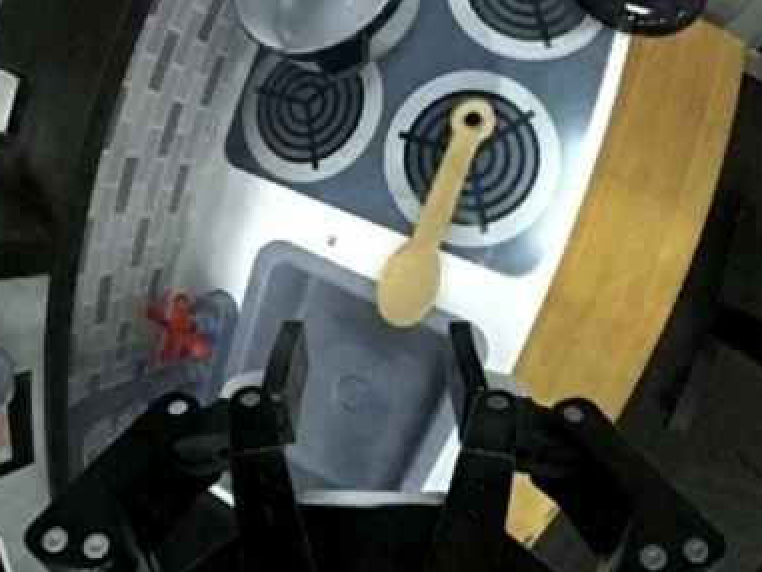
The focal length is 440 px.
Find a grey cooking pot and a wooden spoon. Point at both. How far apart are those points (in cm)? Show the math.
Grey cooking pot: pixel (317, 9), depth: about 31.1 cm
Wooden spoon: pixel (407, 265), depth: about 28.4 cm
Gap in the image plane: about 20.4 cm
Depth gap = 31.1 - 28.4 = 2.7 cm
Total distance = sqrt(gap in the image plane^2 + depth gap^2) = sqrt(20.4^2 + 2.7^2) = 20.6 cm
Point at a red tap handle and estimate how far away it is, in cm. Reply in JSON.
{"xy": [185, 327], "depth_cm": 29.3}
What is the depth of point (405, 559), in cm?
6.2
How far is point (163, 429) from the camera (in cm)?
8.7
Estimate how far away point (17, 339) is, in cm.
10.8
